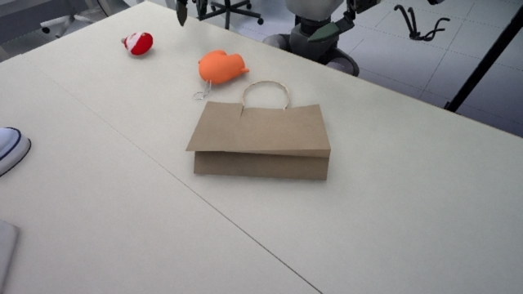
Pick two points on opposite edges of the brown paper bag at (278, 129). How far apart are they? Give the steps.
Real span ≈ 20.9 cm
Edges: (197, 125), (326, 132)
Apparent span = sqrt((326 - 197)^2 + (132 - 125)^2) = 129 px
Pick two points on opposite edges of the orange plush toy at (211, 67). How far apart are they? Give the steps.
Real span ≈ 7.1 cm
Edges: (204, 55), (221, 83)
Apparent span = sqrt((221 - 204)^2 + (83 - 55)^2) = 33 px
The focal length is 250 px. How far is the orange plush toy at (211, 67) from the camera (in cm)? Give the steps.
Distance = focal length * real span / apparent span = 250 * 7.1 / 33 = 53.8 cm
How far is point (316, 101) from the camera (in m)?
0.493
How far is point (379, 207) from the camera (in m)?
0.351
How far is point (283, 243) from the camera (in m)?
0.326
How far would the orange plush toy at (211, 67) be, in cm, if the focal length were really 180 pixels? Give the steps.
Distance = focal length * real span / apparent span = 180 * 7.1 / 33 = 38.7 cm
